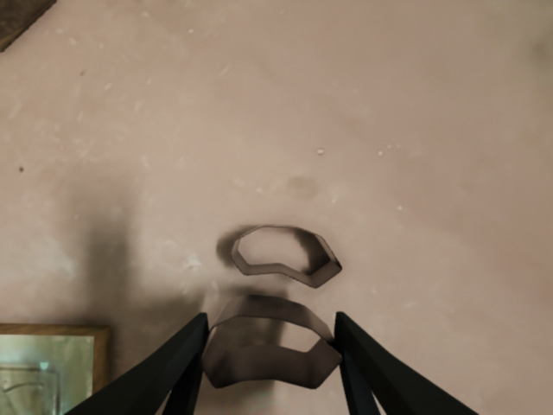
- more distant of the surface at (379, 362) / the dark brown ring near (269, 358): dark brown ring near (269, 358)
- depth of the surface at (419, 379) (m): 0.060
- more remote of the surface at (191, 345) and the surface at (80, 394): surface at (80, 394)
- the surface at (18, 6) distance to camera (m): 0.136
